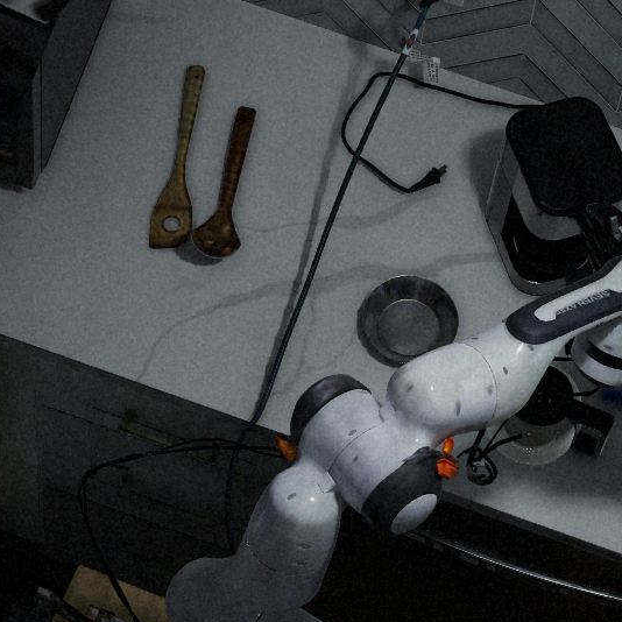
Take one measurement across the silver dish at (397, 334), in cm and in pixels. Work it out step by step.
Physical size ≈ 13.3 cm
Edges: (365, 335), (450, 297)
Size in pixels = sqrt((450 - 365)^2 + (335 - 297)^2) = 93 px
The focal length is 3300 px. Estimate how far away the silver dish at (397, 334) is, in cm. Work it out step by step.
Depth = focal length * physical size / size in pixels = 3300 * 13.3 / 93 = 471.9 cm
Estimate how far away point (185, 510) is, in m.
4.928
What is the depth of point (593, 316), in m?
4.048
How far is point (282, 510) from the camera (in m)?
3.952
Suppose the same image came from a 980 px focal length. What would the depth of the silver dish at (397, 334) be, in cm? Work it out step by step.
Depth = focal length * physical size / size in pixels = 980 * 13.3 / 93 = 140.2 cm
